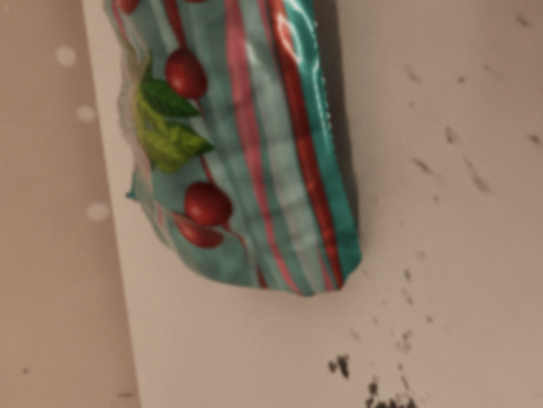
Which is farther from the spot the photo was taken from, the point at (85, 244) or the point at (510, 401)? the point at (85, 244)
What's the distance from my viewpoint to the point at (474, 318)? 24.0 cm
State how much farther from the camera the point at (334, 33) is than the point at (496, 227). 4.4 cm
